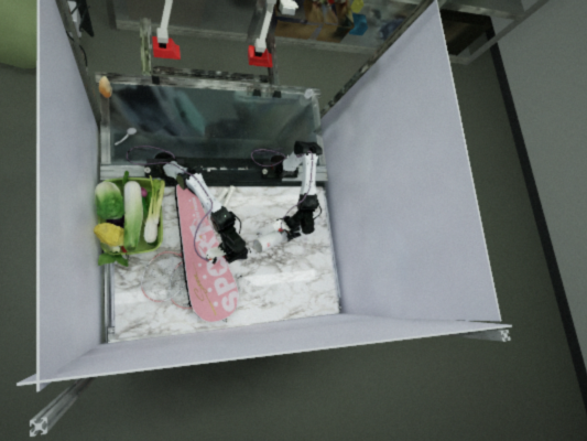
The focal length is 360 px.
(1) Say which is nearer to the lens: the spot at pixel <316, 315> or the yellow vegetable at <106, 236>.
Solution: yellow vegetable at <106, 236>
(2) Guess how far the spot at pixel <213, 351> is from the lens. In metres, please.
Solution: 0.99
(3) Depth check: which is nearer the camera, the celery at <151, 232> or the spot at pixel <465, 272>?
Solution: spot at pixel <465, 272>
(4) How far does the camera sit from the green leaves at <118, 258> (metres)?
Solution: 1.56
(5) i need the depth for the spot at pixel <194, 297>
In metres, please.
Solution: 1.68
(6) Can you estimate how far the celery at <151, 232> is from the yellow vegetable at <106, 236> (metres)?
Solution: 0.19
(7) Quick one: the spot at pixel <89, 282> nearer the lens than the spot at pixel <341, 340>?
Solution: no
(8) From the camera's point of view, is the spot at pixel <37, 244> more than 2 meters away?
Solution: no
